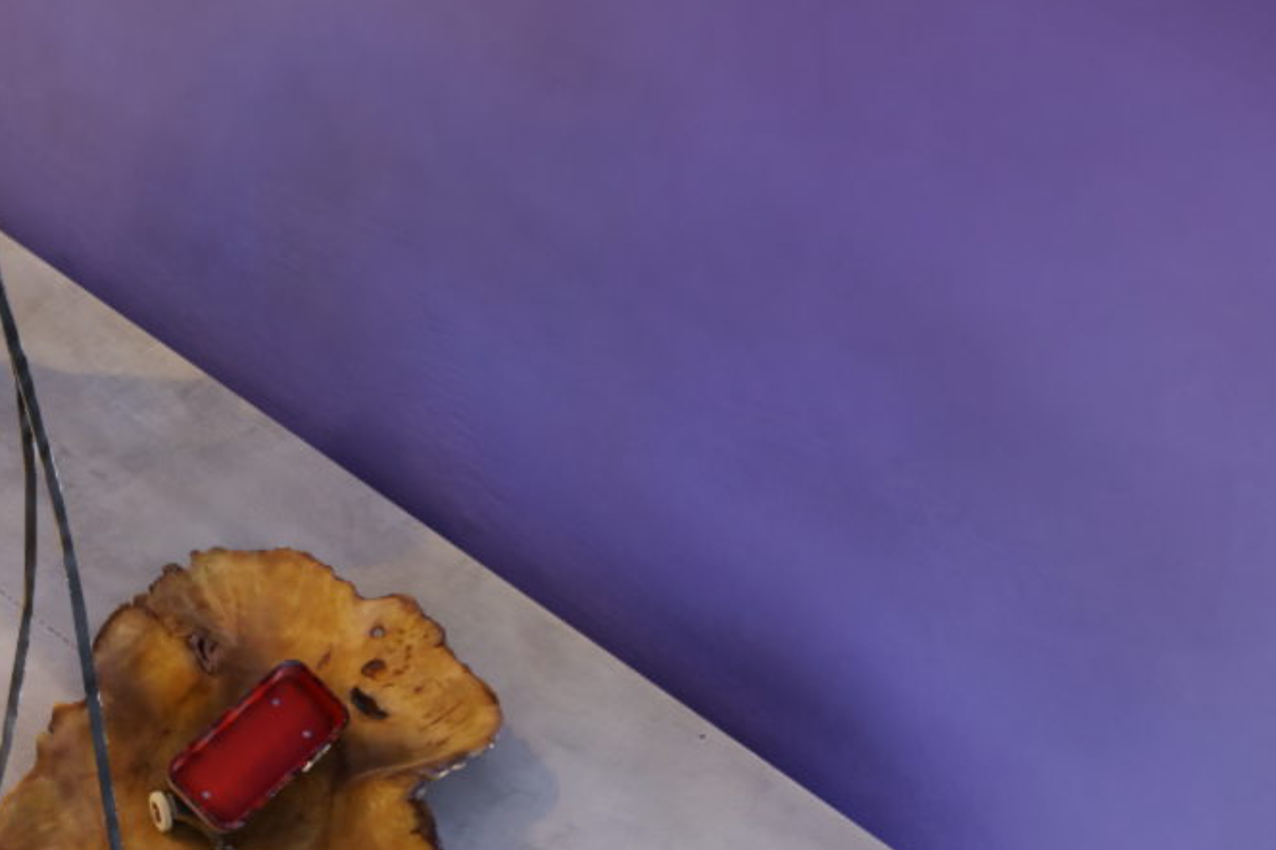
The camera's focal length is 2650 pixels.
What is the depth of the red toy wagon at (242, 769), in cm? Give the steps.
Physical span ≈ 10.5 cm
Opposite edges: (205, 834), (305, 664)
Apparent span = √((305 − 205)² + (834 − 664)²) = 197 px
Distance from the camera = focal length × physical span / apparent span = 2650 × 10.5 / 197 = 141.2 cm
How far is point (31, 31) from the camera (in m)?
1.662
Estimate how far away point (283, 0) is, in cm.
151.3
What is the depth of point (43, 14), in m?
1.646
